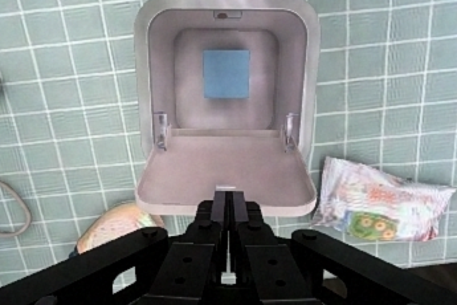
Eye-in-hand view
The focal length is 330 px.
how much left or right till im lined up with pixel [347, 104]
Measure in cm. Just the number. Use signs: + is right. 15.4
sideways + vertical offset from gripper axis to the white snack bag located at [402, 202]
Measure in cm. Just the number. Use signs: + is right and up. (22.4, -9.4)
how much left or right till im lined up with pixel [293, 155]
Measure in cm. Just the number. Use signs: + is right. 5.4
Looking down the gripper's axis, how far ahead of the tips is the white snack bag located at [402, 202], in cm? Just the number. 25.7
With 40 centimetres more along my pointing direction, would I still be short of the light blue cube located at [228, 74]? no
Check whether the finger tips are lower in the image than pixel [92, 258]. no
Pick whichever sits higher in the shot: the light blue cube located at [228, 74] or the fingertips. the light blue cube located at [228, 74]
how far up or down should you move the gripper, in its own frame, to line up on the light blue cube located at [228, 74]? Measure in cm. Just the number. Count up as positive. 6.3
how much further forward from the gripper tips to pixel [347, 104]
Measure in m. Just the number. 0.295
